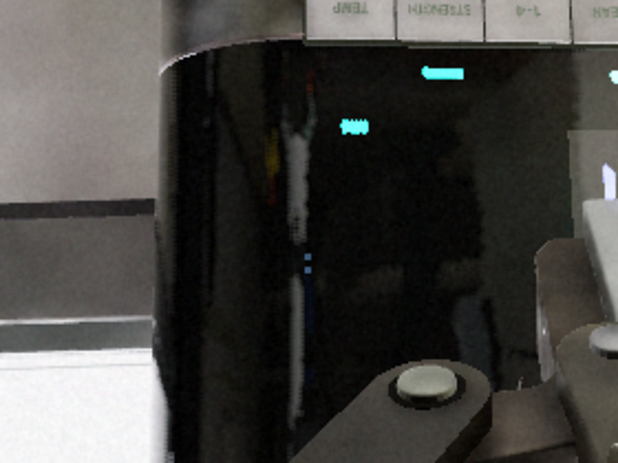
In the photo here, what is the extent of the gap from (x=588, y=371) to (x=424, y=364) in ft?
0.052

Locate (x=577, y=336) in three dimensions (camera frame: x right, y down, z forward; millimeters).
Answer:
(26, 10, 122)

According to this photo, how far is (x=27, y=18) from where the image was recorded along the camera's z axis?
0.701 metres

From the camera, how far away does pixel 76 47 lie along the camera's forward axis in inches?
27.40

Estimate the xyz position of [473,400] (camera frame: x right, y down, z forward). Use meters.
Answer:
(0.015, 0.015, 0.114)

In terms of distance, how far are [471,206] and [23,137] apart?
0.507 metres

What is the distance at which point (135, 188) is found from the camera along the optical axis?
680 mm

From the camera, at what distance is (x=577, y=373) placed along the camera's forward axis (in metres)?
0.116

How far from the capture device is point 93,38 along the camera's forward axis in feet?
2.284

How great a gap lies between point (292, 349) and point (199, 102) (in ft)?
0.159

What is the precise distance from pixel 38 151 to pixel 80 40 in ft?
0.213

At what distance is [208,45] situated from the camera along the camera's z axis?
228 mm

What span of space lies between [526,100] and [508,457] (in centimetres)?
12.0

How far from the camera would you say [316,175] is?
8.57 inches

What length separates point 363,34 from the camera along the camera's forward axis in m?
0.221

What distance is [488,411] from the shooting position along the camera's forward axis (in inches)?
4.52

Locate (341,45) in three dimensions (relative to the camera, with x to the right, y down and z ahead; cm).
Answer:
(0.6, -3.3, 22.1)
